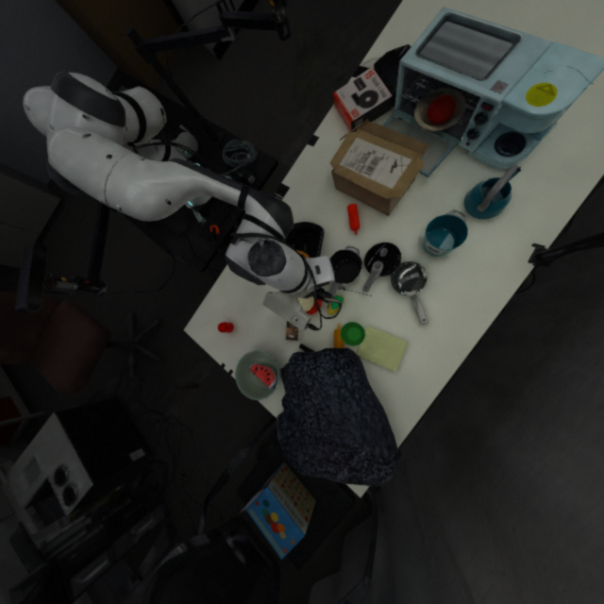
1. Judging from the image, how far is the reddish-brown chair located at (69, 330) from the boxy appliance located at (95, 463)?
91.1 cm
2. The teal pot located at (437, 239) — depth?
78.9 cm
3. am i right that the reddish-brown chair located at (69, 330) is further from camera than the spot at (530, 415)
yes
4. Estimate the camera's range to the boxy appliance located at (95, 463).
157.3 cm
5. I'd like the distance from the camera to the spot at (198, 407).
182.5 cm
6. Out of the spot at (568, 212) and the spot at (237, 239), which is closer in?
the spot at (237, 239)
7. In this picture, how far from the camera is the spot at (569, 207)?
70.1 cm
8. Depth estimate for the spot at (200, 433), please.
179.1 cm
